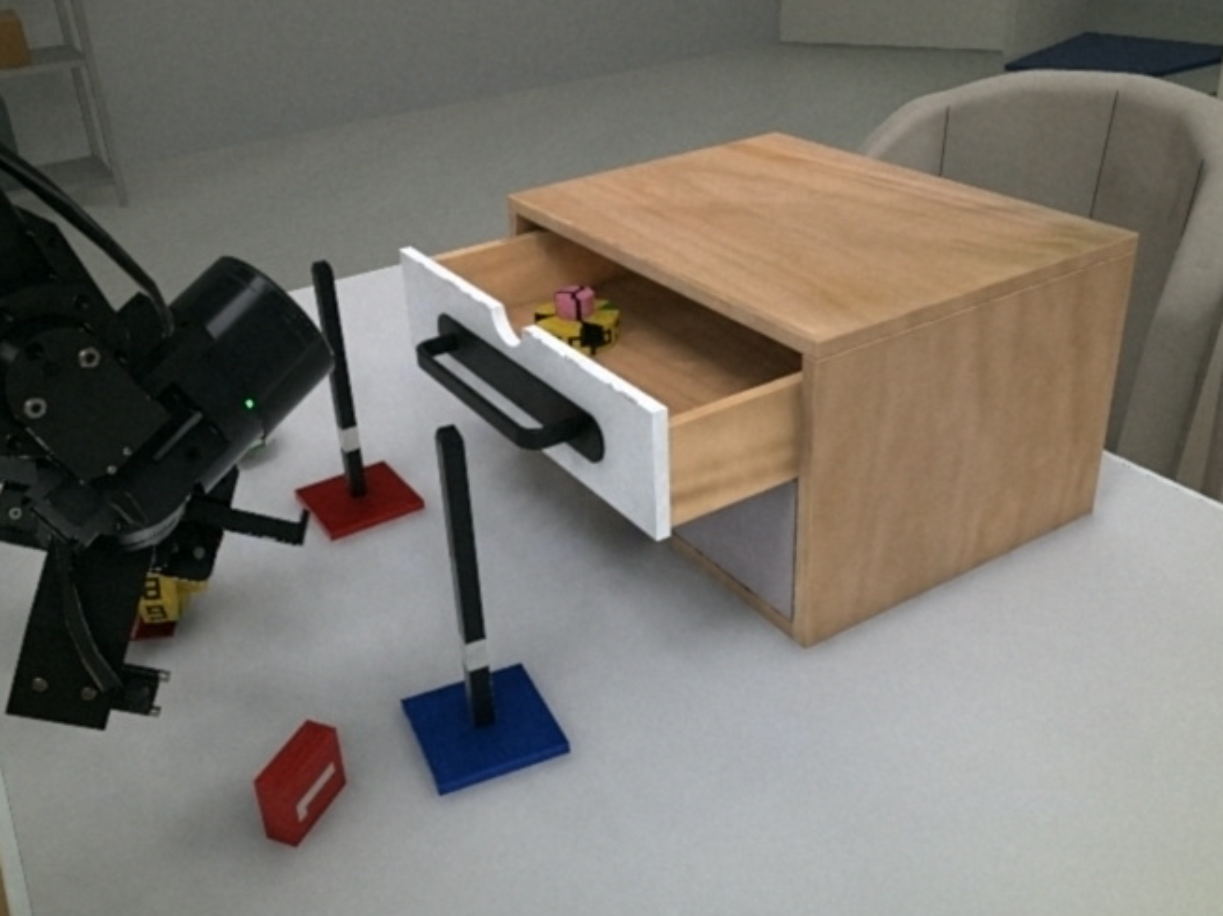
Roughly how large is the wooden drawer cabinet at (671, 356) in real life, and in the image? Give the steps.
Real size: about 49.3 cm
Edge pixels: (404, 282), (1099, 476)
Size in the image = sqrt((1099 - 404)^2 + (476 - 282)^2) = 722 px
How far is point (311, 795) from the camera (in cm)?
61.5
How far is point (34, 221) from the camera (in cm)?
37.8
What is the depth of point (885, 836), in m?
0.591
